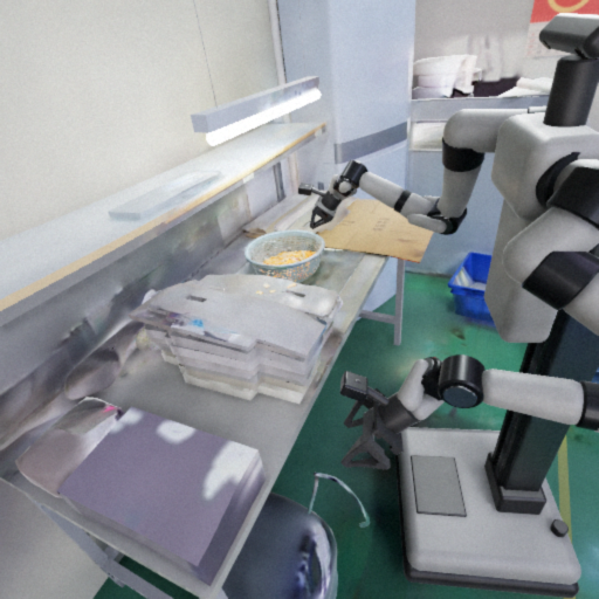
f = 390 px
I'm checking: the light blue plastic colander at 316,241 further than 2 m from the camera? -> no
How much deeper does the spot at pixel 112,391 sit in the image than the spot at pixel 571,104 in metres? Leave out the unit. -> 0.41
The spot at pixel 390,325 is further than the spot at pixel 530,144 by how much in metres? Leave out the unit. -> 1.65
